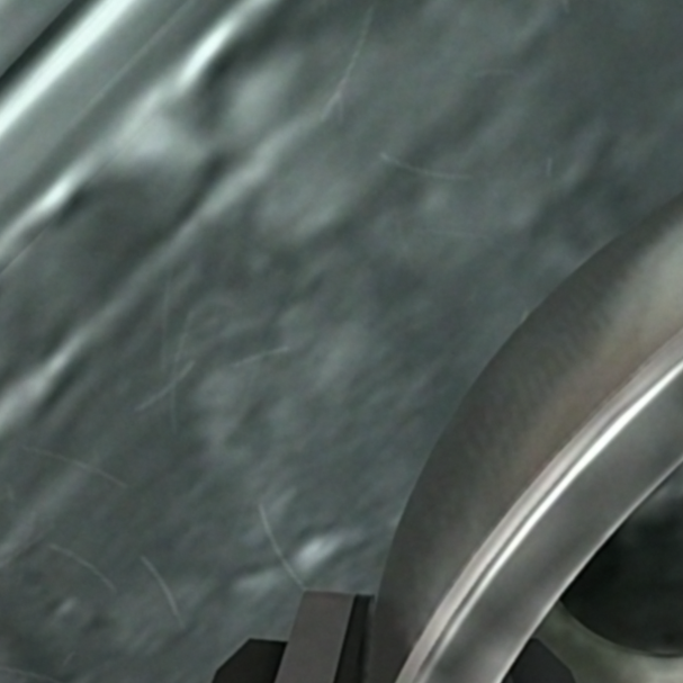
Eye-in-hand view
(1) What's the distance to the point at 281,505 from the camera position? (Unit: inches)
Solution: 7.3 in
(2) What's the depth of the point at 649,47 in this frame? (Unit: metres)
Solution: 0.166 m
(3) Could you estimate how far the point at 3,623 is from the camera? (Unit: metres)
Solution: 0.185 m
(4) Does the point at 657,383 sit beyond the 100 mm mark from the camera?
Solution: No
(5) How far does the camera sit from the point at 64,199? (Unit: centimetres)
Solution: 15.8 cm
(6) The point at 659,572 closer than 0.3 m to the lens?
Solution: Yes
